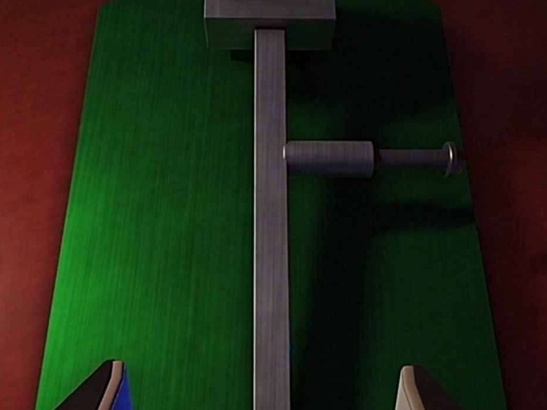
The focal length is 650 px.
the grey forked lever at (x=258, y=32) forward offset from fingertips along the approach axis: 96 millimetres
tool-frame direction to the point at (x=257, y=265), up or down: down
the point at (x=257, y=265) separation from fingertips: 49 millimetres
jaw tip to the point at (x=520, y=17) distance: 185 millimetres
